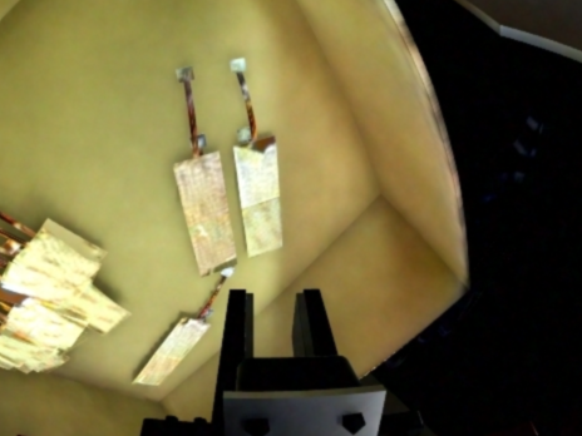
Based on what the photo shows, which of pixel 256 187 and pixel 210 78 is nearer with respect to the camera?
pixel 210 78

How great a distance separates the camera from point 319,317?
0.122 meters

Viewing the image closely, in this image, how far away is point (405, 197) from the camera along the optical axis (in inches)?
7.82

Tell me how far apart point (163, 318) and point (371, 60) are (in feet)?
0.590

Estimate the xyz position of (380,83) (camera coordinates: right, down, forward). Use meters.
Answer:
(0.035, -0.051, 0.120)

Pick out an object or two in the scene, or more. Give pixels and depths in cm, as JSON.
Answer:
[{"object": "cream rectangular strip", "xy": [256, 218], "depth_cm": 18.9}, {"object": "pale beige strip", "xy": [193, 178], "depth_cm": 15.8}]

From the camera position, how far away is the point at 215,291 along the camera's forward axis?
0.201 m

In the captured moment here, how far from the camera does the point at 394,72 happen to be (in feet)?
0.319

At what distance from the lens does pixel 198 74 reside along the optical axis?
13.8 centimetres

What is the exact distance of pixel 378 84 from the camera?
12.4 centimetres

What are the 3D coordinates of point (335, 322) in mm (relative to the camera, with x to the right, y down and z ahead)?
(31, 70, 222)

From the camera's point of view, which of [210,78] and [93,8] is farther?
[210,78]

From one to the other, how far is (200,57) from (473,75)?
0.226m

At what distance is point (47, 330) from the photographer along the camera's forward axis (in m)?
0.137

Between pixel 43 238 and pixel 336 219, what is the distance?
0.174m

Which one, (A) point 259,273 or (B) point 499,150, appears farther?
(B) point 499,150

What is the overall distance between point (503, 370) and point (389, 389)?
8.68 inches

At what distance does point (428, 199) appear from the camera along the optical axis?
165 mm
